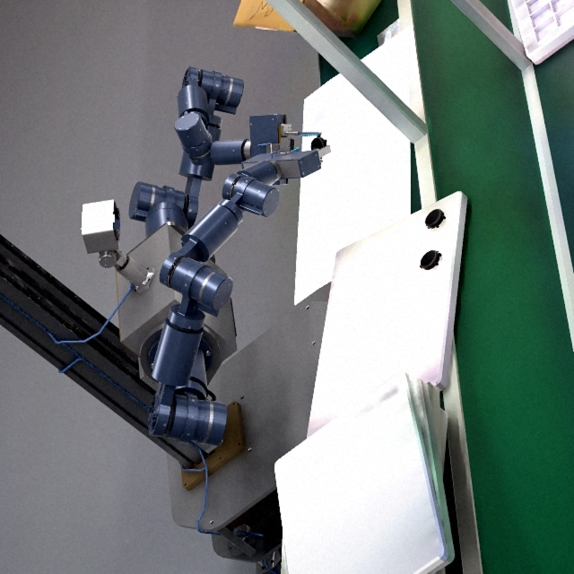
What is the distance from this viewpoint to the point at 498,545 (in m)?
3.848

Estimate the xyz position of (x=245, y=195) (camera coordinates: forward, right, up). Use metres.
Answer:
(4.576, -0.088, 0.195)

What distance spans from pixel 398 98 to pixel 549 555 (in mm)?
1391

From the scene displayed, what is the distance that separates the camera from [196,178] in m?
5.197

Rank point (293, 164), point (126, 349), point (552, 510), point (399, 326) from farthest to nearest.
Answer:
point (126, 349) → point (293, 164) → point (399, 326) → point (552, 510)

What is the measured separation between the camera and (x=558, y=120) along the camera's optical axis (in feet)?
14.763

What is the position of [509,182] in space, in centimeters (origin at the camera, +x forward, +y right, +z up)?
(449.7, 46.4, 21.7)

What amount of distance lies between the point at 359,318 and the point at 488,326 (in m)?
0.361

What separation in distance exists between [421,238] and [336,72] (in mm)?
875

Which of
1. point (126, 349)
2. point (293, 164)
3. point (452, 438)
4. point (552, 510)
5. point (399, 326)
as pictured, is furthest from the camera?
point (126, 349)

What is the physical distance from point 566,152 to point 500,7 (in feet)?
2.115

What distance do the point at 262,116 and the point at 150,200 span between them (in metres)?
0.392

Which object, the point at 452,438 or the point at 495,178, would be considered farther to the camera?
the point at 495,178

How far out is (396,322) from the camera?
4.416m

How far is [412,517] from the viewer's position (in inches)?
151.54

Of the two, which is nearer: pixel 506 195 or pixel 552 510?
pixel 552 510

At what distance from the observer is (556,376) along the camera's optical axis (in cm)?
401.6

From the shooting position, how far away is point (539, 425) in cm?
396.6

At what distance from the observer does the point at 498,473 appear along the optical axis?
3.967m

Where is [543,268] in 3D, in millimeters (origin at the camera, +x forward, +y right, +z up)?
(4242, 503, 36)

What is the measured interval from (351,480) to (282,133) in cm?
112.3

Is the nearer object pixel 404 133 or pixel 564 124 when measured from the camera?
pixel 564 124

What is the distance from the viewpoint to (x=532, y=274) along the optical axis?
4254 mm
